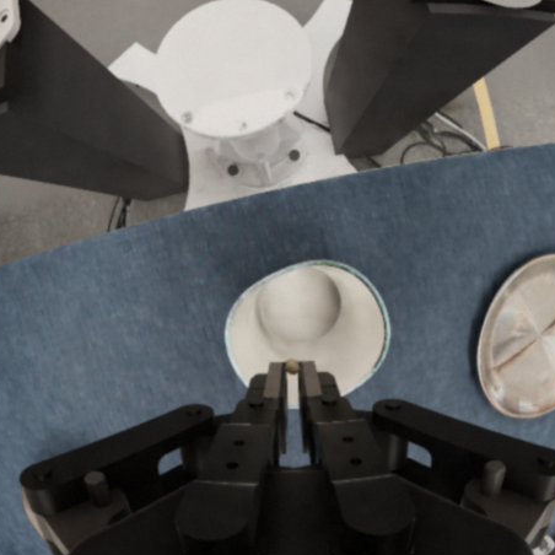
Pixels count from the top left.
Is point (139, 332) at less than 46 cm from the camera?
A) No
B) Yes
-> B) Yes
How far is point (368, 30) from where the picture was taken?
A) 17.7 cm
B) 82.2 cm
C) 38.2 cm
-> C) 38.2 cm
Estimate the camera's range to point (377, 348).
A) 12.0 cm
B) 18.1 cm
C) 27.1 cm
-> B) 18.1 cm
